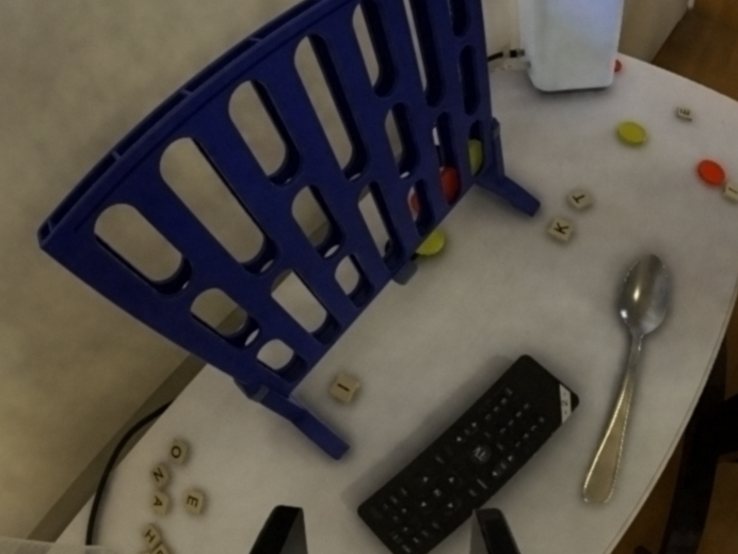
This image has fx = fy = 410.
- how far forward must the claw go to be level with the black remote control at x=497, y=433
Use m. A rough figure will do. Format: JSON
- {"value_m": 0.15}
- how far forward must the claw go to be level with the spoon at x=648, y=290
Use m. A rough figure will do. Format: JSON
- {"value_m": 0.19}
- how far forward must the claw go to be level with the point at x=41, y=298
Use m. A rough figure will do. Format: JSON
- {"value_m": 0.15}
